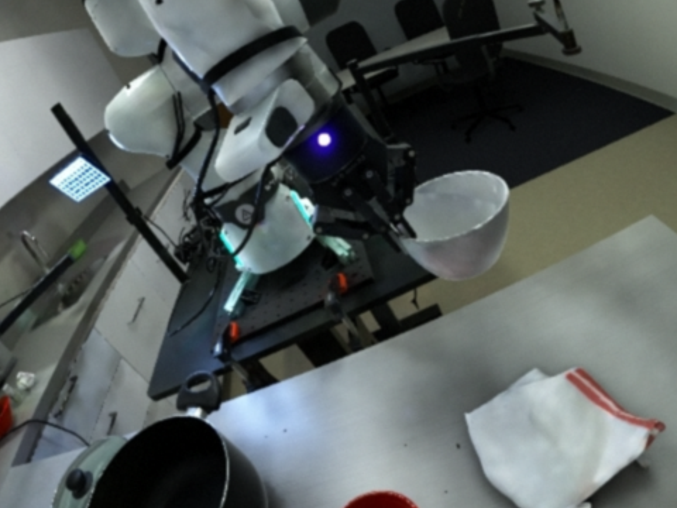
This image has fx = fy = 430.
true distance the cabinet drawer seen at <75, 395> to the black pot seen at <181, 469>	85.3cm
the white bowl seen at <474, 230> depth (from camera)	38.2cm
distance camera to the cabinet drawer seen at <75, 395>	114.4cm
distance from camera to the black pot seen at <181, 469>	55.5cm
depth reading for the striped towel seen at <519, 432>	38.3cm
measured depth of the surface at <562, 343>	46.9cm
